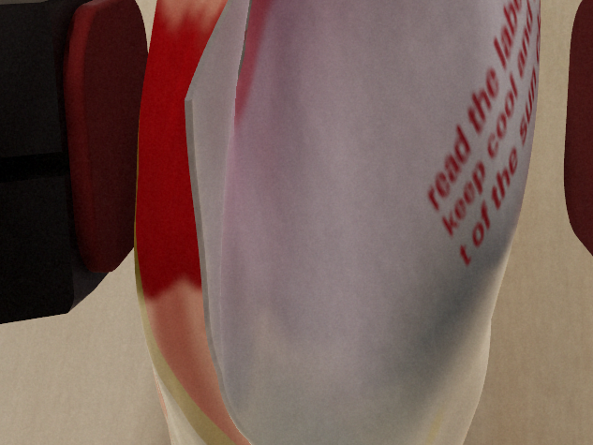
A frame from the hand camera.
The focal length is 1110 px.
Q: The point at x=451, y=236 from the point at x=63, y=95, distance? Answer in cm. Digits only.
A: 5.3
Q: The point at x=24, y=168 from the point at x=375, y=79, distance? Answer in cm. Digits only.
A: 5.7
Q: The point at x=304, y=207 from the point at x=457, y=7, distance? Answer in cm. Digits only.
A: 3.1
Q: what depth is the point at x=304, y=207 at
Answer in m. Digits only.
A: 0.087
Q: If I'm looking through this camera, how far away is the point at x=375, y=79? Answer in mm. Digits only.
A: 97
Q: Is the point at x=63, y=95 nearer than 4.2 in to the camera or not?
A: No
